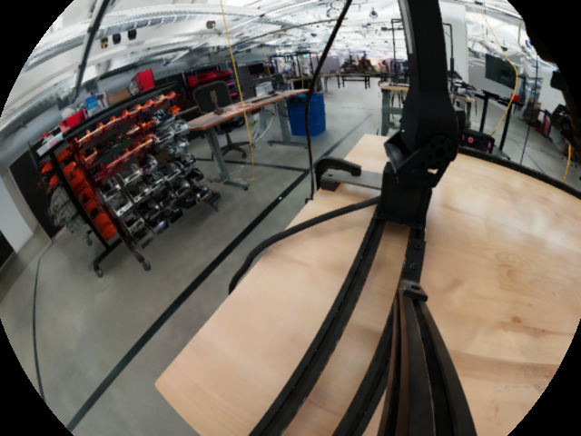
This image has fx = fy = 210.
Query: So which is further, pixel [362, 415] or pixel [462, 244]? Reply in plain English.
Result: Of pixel [362, 415] and pixel [462, 244], the one farther from the camera is pixel [462, 244].
Query: What's the camera's distance to pixel [299, 272]? No need to be exact. Reply in plain English.
Result: The camera is separated from pixel [299, 272] by 25 cm.
Query: Estimate depth: pixel [242, 217]. No need to be exact. Reply in plain English.
Result: From the viewpoint of this photo, pixel [242, 217] is 177 cm away.
Query: Of the two, pixel [204, 396] and pixel [201, 285], which one is farther back? Reply in plain English.
Result: Of pixel [204, 396] and pixel [201, 285], the more remote from the camera is pixel [201, 285].
Query: What is the distance between the camera and pixel [327, 367]? No need to be exact. Reply in plain English.
Result: Judging by eye, pixel [327, 367] is 16 cm from the camera.
